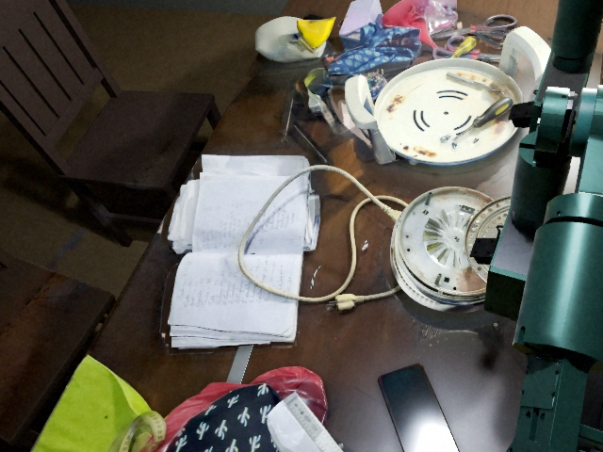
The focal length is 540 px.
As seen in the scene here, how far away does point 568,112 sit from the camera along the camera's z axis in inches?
16.27

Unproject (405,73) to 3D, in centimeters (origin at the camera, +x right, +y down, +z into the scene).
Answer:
(22.4, -32.7, 115.8)

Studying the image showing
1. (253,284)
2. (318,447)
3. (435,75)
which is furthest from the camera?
(435,75)

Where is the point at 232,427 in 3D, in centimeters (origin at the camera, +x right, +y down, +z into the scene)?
(-9.8, 28.5, 76.4)

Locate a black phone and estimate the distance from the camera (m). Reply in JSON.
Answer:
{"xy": [409, 392], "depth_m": 0.799}

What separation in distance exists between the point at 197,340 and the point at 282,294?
166 mm

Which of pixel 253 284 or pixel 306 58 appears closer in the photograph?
pixel 253 284

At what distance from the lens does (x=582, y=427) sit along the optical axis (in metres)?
0.343

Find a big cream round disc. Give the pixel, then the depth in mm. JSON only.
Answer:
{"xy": [412, 97], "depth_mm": 1130}

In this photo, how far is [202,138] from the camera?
7.846 ft

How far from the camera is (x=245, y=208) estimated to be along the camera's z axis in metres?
1.042

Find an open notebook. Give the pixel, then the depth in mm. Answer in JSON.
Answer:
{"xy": [217, 307], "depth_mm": 944}

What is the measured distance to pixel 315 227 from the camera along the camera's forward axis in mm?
1013

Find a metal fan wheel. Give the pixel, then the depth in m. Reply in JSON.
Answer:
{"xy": [448, 236], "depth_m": 0.834}

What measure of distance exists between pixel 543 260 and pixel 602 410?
2.864ft

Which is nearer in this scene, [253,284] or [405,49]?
[253,284]

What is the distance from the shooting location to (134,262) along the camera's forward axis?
2.066 meters

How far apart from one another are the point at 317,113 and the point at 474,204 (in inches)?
18.22

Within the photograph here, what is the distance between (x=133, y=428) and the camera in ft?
2.765

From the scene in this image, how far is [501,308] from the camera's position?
56.3 cm

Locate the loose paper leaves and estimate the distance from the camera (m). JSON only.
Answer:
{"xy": [187, 204], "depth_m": 1.080}

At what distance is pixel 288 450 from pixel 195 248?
1.386ft

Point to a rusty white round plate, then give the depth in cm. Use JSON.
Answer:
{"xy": [460, 277], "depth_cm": 80.5}
